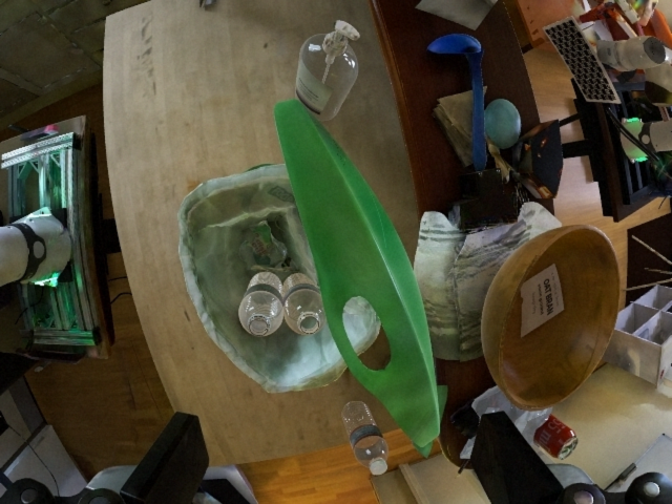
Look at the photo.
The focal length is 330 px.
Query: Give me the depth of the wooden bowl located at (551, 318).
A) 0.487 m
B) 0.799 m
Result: A
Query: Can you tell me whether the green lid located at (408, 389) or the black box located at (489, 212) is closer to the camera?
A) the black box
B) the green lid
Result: B
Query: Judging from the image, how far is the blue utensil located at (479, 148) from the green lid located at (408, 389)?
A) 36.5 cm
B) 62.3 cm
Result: A
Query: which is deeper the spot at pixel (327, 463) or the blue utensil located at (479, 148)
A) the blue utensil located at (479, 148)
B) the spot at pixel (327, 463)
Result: B
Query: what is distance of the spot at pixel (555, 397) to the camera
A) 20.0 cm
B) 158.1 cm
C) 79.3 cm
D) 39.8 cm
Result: D
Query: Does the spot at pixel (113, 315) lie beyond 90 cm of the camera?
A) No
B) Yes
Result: B
